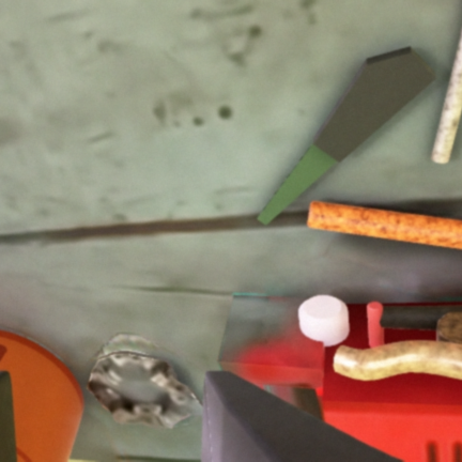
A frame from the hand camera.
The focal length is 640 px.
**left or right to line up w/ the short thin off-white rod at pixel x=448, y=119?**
right

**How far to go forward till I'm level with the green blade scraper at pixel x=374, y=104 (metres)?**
around 0.178 m

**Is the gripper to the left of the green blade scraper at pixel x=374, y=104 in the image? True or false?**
true

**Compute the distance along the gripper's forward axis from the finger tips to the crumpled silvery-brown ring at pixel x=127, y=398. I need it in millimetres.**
around 264 mm

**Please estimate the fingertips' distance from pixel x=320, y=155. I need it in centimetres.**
around 20.6 cm

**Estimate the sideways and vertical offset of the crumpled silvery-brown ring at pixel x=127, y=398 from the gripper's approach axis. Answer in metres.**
0.006 m to the left, 0.163 m down

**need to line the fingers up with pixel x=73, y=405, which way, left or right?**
left

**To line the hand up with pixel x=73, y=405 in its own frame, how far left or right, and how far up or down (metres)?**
0.038 m to the left, 0.167 m down

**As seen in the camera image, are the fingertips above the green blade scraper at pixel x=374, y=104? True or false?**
false

